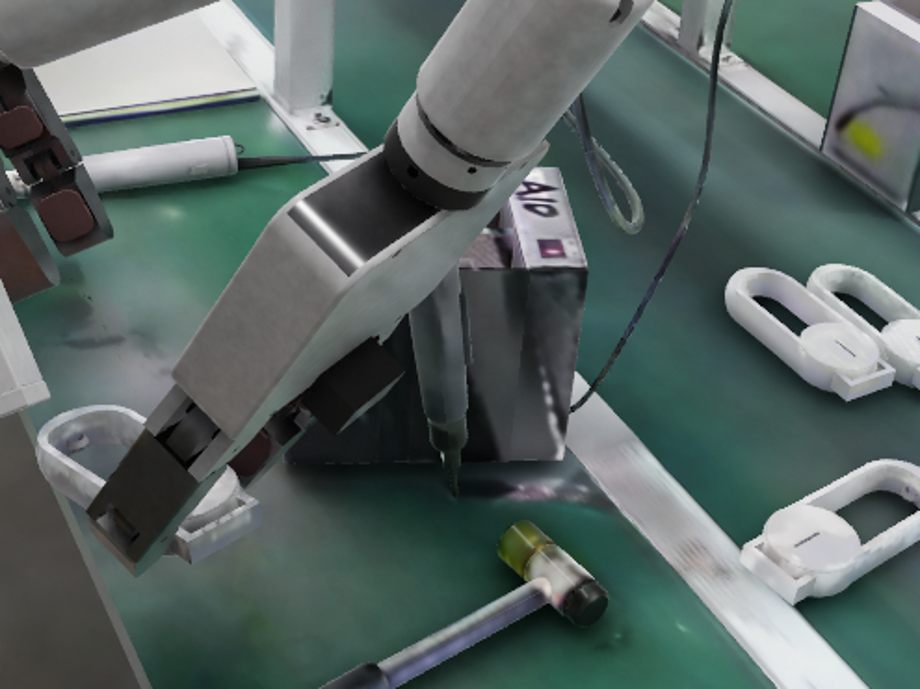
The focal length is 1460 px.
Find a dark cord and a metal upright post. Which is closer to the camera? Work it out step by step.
Dark cord: at (586, 140), depth ~ 71.6 cm
Metal upright post: at (294, 54), depth ~ 131.1 cm
Comparison: 71.6 < 131.1
Answer: dark cord
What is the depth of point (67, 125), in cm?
127.7
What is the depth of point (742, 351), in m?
1.114
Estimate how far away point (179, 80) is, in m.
1.355
